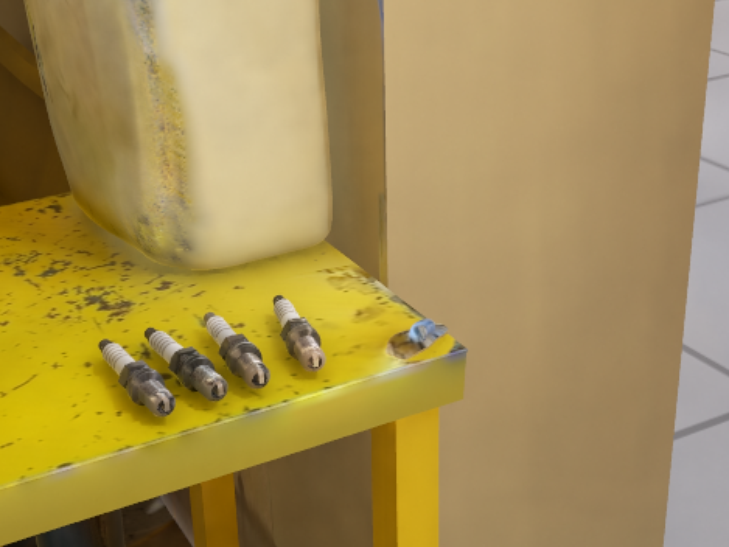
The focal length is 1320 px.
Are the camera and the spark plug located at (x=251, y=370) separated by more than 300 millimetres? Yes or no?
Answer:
Yes
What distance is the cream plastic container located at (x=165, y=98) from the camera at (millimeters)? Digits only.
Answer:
820
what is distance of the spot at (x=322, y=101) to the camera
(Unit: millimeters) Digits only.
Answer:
881
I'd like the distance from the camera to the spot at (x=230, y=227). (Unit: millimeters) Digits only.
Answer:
870
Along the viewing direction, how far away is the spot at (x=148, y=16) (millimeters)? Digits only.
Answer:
799
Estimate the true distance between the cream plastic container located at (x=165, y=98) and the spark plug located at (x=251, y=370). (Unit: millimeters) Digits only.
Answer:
196
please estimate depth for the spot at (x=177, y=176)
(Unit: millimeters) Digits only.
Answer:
842
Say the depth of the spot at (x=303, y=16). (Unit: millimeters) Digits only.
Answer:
847
